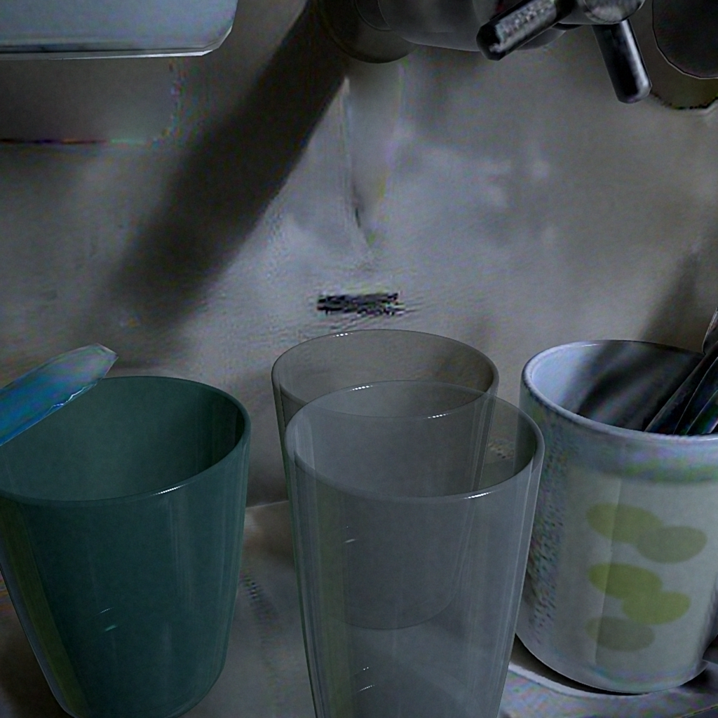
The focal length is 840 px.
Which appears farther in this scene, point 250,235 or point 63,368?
point 250,235

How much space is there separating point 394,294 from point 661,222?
14.5cm

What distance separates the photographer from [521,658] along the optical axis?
0.307 metres

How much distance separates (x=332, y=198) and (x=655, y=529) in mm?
186

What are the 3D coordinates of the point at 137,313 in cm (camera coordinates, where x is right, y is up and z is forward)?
(-9.1, 1.9, 34.6)

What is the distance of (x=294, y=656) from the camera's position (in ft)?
1.006

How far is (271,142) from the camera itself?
339mm

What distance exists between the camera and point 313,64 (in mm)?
333

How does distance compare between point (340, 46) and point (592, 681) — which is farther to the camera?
point (340, 46)

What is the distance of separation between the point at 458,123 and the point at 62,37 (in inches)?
6.77

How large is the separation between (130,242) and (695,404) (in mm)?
219

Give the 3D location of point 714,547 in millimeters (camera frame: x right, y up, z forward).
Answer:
(111, -59, 264)

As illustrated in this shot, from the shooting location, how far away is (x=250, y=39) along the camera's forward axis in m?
0.322

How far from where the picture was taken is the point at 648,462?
9.82 inches

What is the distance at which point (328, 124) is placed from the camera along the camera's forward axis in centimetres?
34.4

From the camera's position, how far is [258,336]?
368 mm
